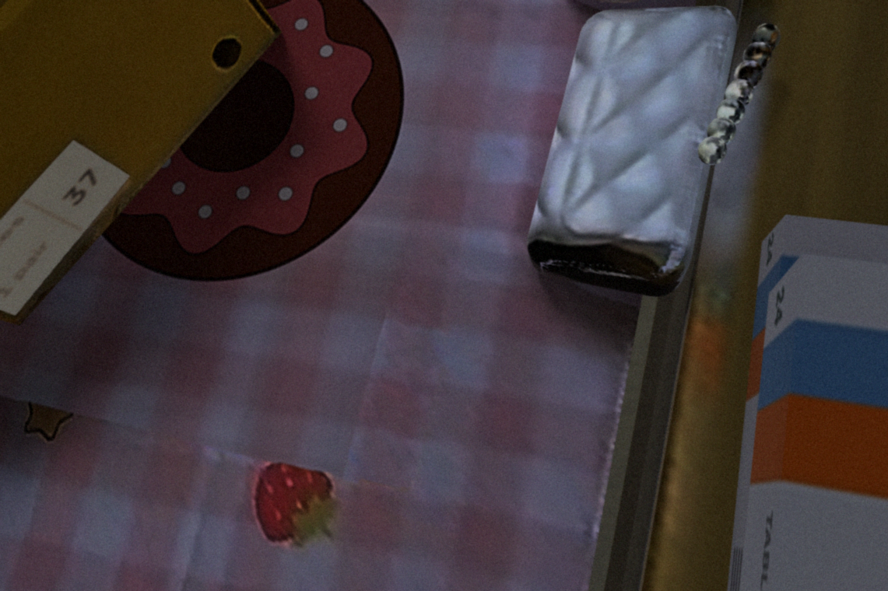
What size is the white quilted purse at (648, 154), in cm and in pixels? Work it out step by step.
Actual size ≈ 12.6 cm
Edge pixels: (614, 289), (687, 7)
Size in pixels = √((687 − 614)² + (289 − 7)²) = 291 px
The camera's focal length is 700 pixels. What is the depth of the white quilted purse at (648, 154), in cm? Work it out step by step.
Distance from the camera = focal length × actual size / size in pixels = 700 × 12.6 / 291 = 30.3 cm
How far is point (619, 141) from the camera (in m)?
0.294
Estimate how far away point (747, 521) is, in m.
0.218
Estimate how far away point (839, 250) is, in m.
0.235
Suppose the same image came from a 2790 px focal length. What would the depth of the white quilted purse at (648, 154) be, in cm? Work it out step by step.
Distance from the camera = focal length × actual size / size in pixels = 2790 × 12.6 / 291 = 120.8 cm
